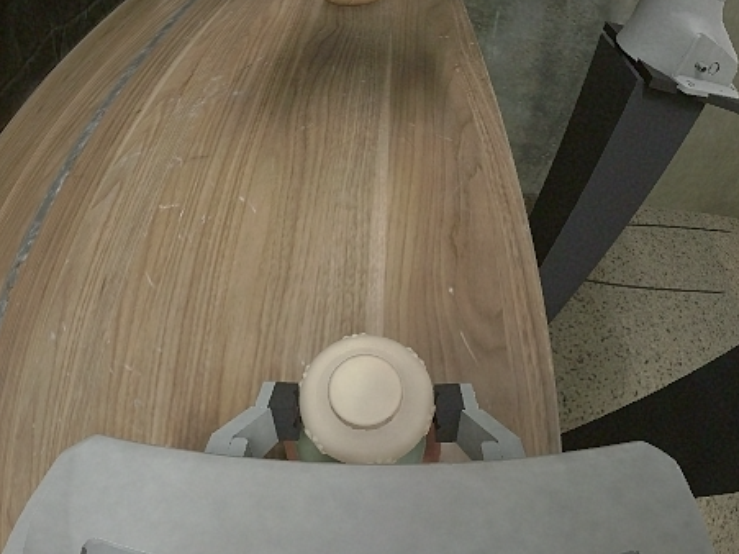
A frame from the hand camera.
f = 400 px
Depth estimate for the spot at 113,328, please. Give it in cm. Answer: 25.6 centimetres
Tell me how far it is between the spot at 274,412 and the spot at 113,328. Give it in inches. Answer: 7.7 inches
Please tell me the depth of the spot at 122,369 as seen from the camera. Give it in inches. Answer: 9.4 inches
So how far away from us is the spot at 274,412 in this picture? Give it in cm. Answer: 13.8 centimetres
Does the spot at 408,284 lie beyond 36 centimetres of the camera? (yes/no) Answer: no
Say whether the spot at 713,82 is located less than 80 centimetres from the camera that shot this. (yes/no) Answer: yes
